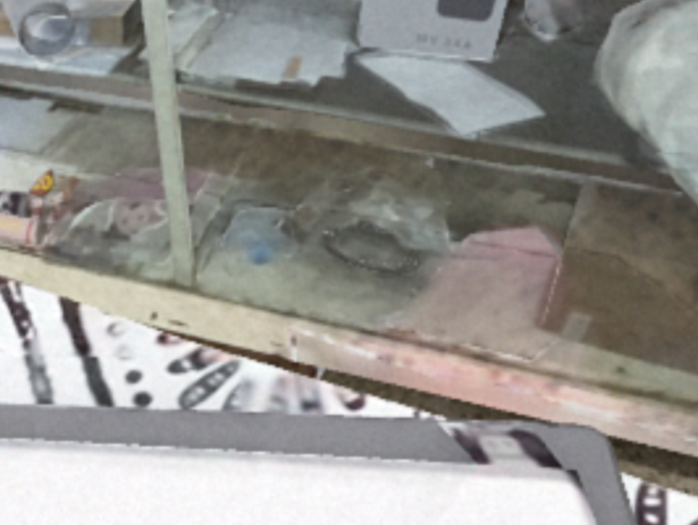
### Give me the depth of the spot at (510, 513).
21.8 cm.

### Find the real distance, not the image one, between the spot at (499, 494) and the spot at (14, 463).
15.6 cm.

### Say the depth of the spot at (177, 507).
21.1 cm.

